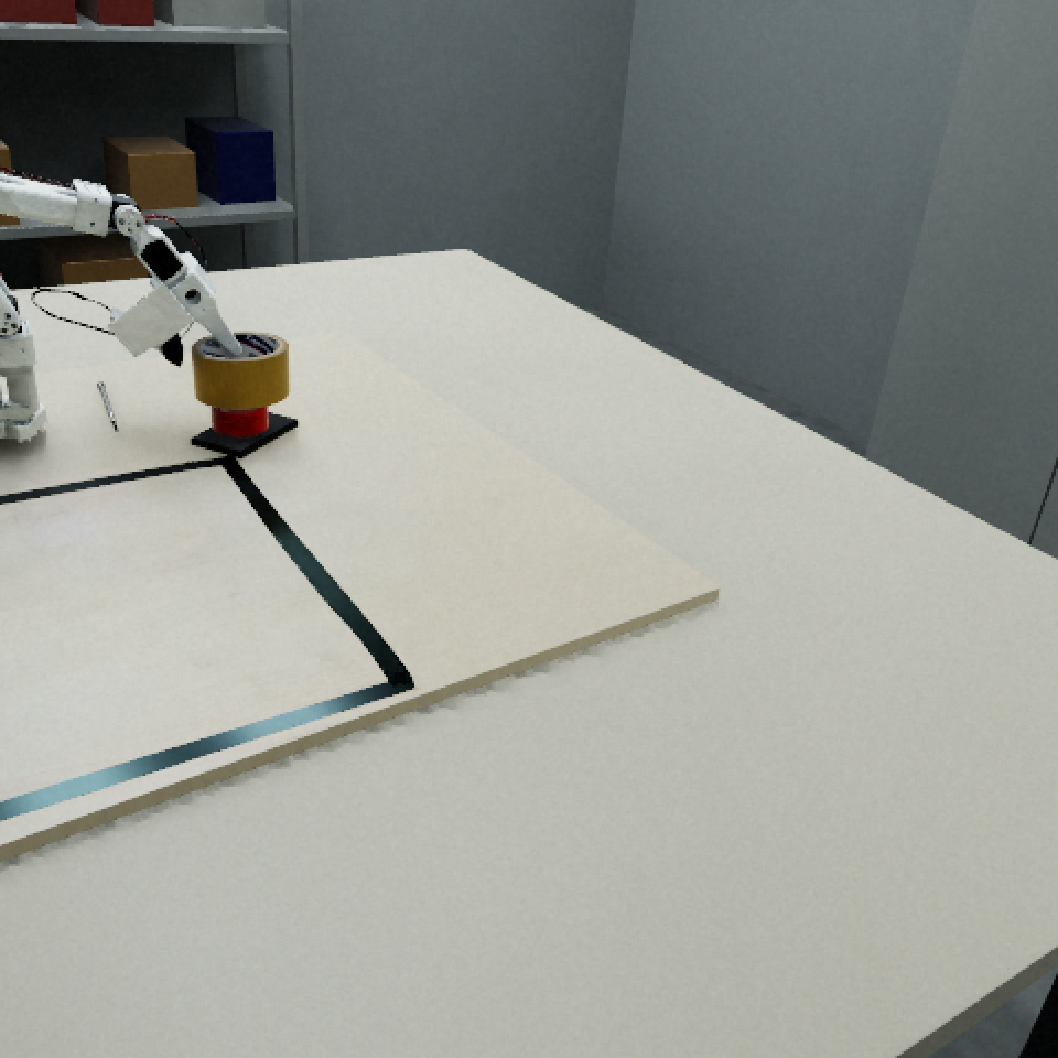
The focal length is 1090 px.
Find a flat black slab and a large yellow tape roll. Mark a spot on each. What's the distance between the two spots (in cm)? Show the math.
Flat black slab: at (217, 439), depth ≈ 106.8 cm
Large yellow tape roll: at (270, 364), depth ≈ 103.1 cm
Gap in the image plane ≈ 9.1 cm
Depth gap = 106.8 - 103.1 = 3.7 cm
Straight-line distance = √(gap in the image plane² + depth gap²) = √(9.1² + 3.7²) = 9.8 cm
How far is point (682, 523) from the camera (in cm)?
103.5
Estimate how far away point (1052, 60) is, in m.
1.997
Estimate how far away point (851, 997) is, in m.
0.582
